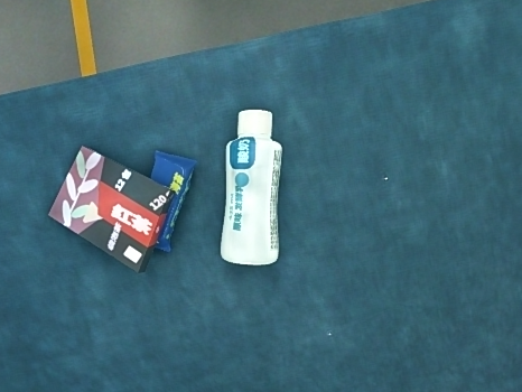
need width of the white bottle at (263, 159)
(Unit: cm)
5.7 cm wide.
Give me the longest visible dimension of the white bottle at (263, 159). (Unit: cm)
About 14.2 cm.
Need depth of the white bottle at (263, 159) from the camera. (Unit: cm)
Depth: 44.5 cm.
